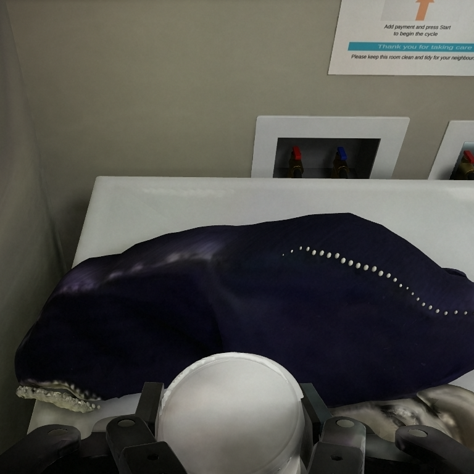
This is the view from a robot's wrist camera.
### I'm aiming for the navy blue cloth at pixel <377, 327>: left or right from here? Format: JSON
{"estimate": "right"}

### How far does the navy blue cloth at pixel <377, 327> lie from the point of view of this shot (metres)? A rough figure will do. Format: JSON
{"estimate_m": 0.49}

